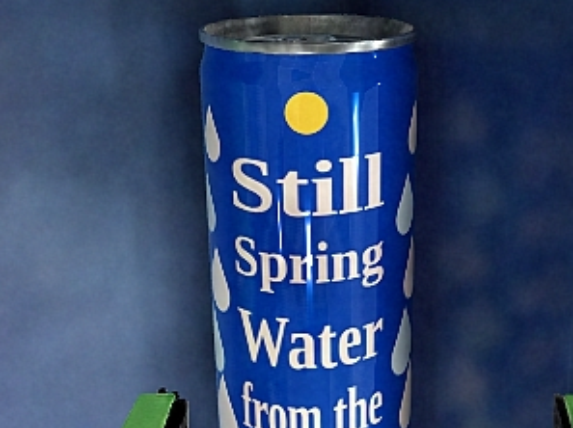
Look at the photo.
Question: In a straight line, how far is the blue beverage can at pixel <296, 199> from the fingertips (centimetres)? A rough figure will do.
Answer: The distance separating the blue beverage can at pixel <296, 199> from the fingertips is 5 centimetres.

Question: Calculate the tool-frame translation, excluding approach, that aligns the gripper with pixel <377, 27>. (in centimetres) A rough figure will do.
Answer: To center pixel <377, 27> on the tool axis, the gripper moves 0 centimetres to the right and 6 centimetres up.

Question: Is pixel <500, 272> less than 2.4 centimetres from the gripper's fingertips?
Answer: Nope.

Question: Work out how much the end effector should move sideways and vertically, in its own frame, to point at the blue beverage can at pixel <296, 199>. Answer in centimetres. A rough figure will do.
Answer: To center the blue beverage can at pixel <296, 199> on the tool axis, the gripper moves 2 centimetres to the left and 3 centimetres up.

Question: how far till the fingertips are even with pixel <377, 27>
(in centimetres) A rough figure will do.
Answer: Projected onto the approach axis, the distance from the fingertips to pixel <377, 27> comes to 7 centimetres.

